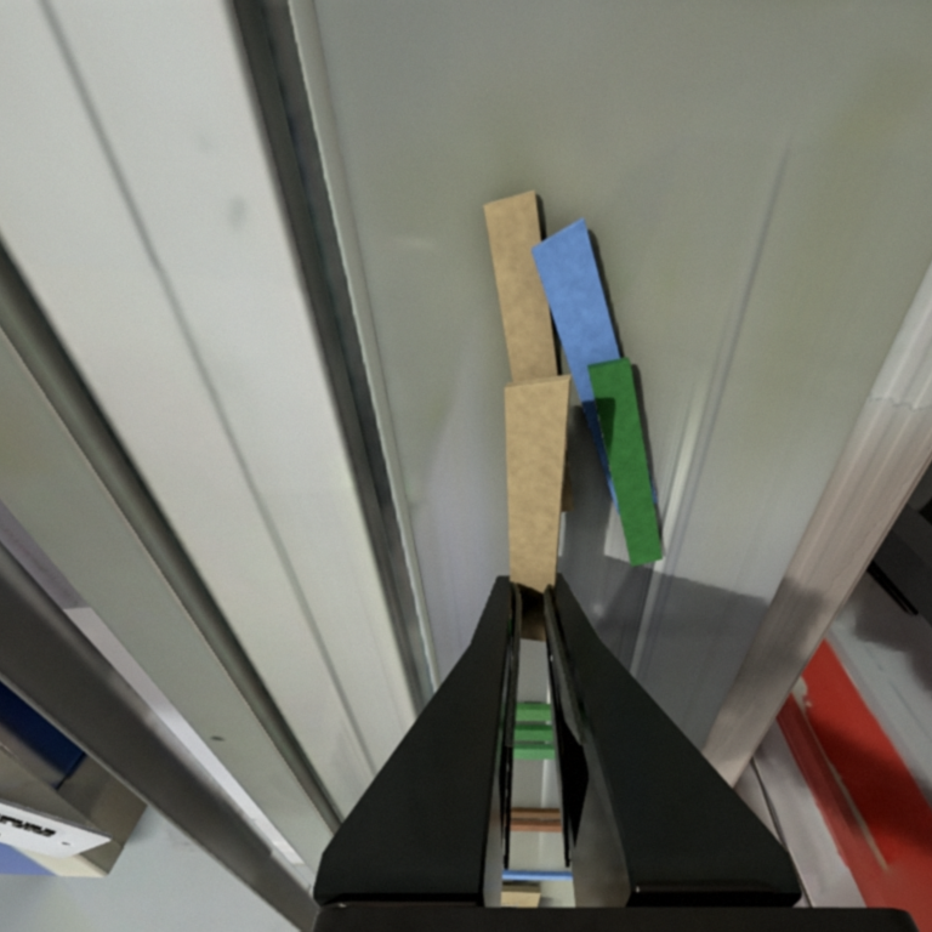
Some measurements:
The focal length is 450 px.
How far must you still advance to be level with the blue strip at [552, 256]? 20 mm
